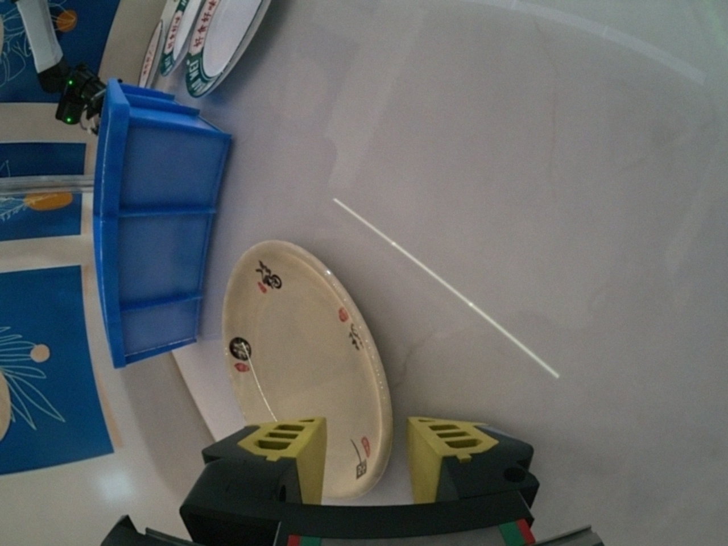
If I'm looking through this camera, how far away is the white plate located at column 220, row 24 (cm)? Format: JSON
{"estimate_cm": 24.1}
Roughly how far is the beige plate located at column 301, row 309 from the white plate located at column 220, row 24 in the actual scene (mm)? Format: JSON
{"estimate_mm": 297}
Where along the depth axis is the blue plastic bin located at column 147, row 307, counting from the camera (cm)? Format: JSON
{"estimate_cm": 24.5}
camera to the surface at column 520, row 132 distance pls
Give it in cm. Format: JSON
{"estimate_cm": 9.7}
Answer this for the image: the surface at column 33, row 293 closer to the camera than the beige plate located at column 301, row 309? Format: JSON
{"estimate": false}
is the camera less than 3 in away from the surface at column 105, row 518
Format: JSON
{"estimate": false}
